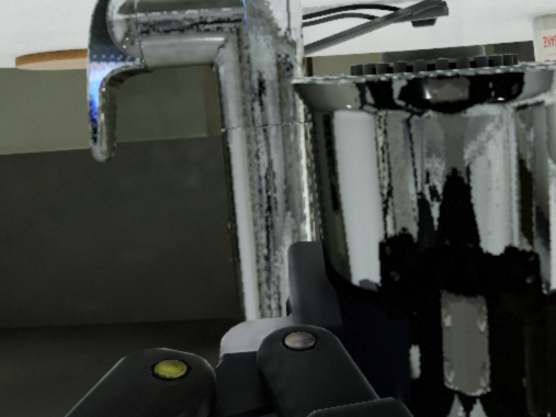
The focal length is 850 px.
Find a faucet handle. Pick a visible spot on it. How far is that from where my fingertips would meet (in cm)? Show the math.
Where the fingertips would meet: pixel (424, 283), depth ≈ 16.6 cm
Faucet handle: pixel (108, 46), depth ≈ 36.6 cm
Forward = object depth − fingertip depth = 36.6 − 16.6 = 20.0 cm
Right of the fingertips ≈ -9.6 cm
Down from the fingertips ≈ -5.7 cm
Distance = √(forward² + right² + down²) = √(20.0² + (-9.6)² + (-5.7)²) = 22.9 cm
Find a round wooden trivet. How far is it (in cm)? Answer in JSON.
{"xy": [58, 60], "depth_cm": 110.1}
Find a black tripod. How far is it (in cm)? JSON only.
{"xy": [427, 9], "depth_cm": 82.8}
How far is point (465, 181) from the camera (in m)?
0.123
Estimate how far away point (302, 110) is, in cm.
36.0
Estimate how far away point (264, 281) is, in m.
0.351
